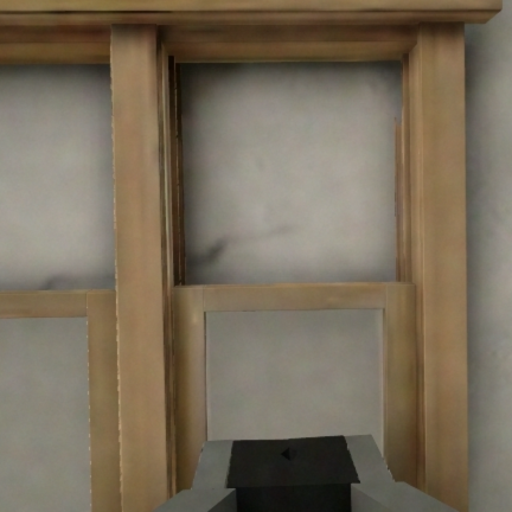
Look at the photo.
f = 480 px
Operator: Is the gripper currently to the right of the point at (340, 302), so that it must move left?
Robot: no
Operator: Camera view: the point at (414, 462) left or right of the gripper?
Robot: right
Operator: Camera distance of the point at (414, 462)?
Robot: around 106mm
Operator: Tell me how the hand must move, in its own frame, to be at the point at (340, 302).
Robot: 12mm right, 27mm up and 18mm forward
